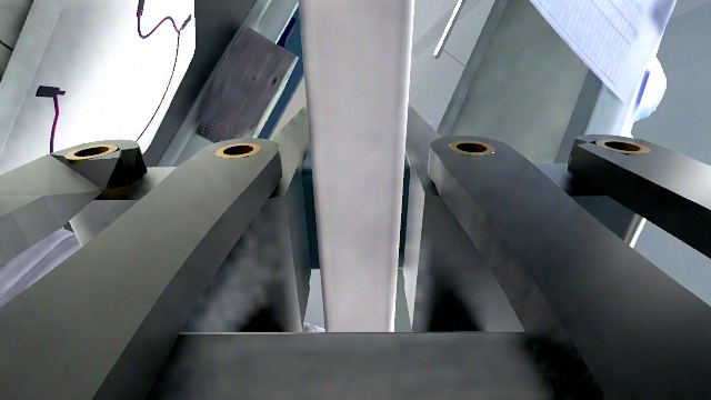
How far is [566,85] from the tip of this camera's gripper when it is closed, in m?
0.546

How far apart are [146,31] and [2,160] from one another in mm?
146

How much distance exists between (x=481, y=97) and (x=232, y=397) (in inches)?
32.01

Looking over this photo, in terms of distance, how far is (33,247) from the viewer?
188 millimetres

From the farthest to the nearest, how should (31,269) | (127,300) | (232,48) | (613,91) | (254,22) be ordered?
(254,22), (232,48), (613,91), (31,269), (127,300)

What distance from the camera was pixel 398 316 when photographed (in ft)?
2.034

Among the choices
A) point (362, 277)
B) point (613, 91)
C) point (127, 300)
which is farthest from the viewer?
point (613, 91)

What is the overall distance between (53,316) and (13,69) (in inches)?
10.01

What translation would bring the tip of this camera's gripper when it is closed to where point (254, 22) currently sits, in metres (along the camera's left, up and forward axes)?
(0.205, 0.337, 0.564)

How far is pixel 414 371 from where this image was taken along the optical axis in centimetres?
2.2

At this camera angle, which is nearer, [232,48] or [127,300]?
[127,300]

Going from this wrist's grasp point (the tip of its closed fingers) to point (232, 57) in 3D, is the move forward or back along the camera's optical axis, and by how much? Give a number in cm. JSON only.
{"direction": "forward", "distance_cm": 50.1}

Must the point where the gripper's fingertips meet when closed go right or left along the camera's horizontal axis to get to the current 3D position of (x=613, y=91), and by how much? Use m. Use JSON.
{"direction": "right", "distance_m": 0.335}

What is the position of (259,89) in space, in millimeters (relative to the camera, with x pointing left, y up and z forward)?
(181, 208, 626)

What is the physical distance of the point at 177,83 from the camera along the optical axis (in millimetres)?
406

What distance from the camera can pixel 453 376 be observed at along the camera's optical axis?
22mm

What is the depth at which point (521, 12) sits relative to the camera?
2.515 ft

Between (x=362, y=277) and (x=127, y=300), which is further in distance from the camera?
(x=362, y=277)

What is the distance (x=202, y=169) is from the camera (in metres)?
0.040

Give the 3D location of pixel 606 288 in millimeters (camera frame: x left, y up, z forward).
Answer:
(-16, -6, 21)

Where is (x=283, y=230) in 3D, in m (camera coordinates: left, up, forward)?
(0.010, -0.004, 0.046)

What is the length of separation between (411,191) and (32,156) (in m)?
0.285

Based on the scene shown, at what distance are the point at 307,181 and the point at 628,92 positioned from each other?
549 millimetres

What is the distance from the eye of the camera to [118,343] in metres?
0.018

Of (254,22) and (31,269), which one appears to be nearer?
(31,269)

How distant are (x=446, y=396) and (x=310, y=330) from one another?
0.714ft

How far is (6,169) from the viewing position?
207 mm
